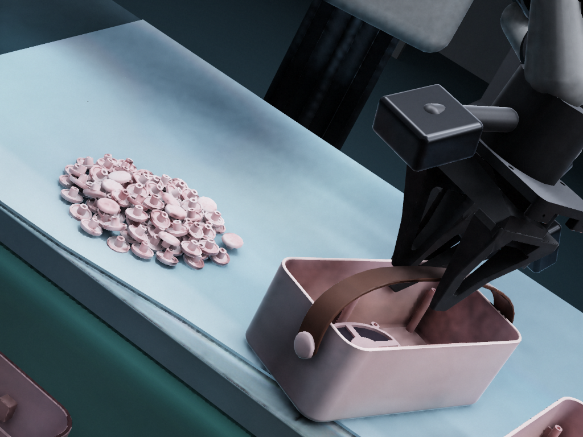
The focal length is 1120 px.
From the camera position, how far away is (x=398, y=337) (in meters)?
0.80

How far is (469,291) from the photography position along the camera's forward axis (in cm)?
67.3

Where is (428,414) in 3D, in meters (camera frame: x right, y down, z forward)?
(0.089, 0.128, 0.734)

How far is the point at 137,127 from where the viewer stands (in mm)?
904

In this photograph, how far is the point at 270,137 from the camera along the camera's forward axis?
3.326 ft

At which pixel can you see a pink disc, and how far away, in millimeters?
(81, 214), 744 millimeters

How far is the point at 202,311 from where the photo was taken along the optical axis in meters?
0.72

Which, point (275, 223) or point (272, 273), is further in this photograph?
point (275, 223)

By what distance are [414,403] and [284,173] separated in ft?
0.99

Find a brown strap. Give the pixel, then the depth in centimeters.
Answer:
[381, 277], 66.1 centimeters

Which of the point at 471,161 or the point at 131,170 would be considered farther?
the point at 131,170

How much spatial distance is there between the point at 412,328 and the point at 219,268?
0.486 ft

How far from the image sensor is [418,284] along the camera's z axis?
79.2 cm

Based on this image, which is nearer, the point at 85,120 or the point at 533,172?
the point at 533,172

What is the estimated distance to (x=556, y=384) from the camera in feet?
2.80

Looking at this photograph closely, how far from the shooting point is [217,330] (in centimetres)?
70.5

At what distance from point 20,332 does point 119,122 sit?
0.920 feet

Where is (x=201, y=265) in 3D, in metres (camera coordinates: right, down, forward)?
(-0.061, 0.032, 0.760)

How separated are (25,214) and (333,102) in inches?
22.21
